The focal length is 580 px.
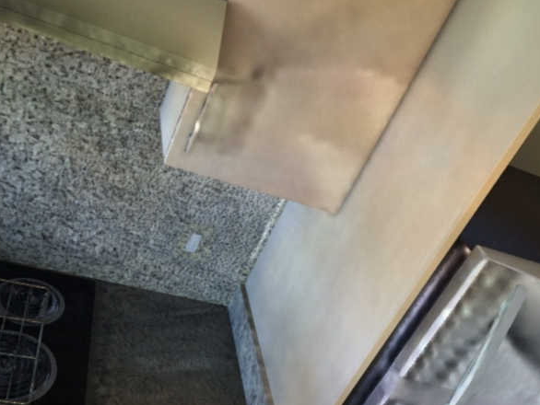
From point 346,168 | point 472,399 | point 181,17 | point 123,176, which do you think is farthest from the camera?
point 123,176

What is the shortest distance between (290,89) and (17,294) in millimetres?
924

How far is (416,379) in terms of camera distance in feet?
3.647

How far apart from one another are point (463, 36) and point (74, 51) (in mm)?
896

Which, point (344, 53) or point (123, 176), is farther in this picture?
point (123, 176)

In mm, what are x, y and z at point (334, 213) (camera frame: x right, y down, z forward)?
(160, 26, 1435)

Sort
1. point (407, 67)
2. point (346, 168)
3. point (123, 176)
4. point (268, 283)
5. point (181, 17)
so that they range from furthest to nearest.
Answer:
point (268, 283), point (123, 176), point (346, 168), point (407, 67), point (181, 17)

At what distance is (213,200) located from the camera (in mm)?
1691

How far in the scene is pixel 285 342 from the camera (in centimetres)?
151.5

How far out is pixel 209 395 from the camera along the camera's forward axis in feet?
5.110

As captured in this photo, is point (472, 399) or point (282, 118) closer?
point (472, 399)

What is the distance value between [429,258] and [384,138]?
0.361m

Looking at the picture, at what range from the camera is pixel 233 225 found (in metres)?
1.751

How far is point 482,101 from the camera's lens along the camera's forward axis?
41.39 inches

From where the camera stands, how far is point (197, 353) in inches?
65.83

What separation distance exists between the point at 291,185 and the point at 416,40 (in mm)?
427

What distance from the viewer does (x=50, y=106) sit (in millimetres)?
1456

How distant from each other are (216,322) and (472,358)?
0.924 meters

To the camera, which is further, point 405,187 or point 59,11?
point 405,187

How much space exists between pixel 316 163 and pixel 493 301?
1.673 feet

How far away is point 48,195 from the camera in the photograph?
1586 mm

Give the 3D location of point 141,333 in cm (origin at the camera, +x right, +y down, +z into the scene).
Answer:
(-36.7, 37.5, 164.6)

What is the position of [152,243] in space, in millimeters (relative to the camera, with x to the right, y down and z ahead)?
(-353, 123, 1732)
